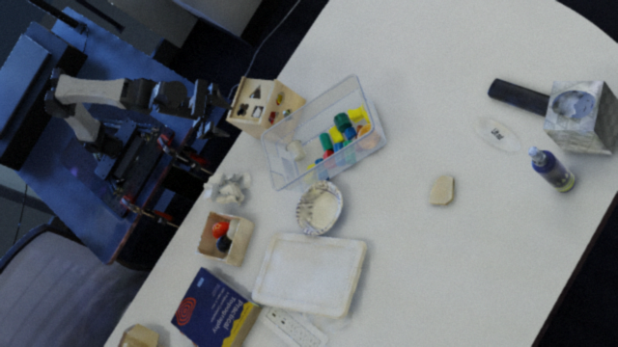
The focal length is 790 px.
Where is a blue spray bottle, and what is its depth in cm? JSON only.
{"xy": [546, 169], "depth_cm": 164.2}
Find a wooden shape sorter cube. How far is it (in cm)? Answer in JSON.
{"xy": [263, 93], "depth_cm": 224.0}
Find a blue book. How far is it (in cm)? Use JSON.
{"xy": [229, 316], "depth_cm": 213.8}
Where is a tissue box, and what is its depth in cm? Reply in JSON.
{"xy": [592, 111], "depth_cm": 163.3}
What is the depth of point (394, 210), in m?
2.00
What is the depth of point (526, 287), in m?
1.72
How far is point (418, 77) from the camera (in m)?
2.10
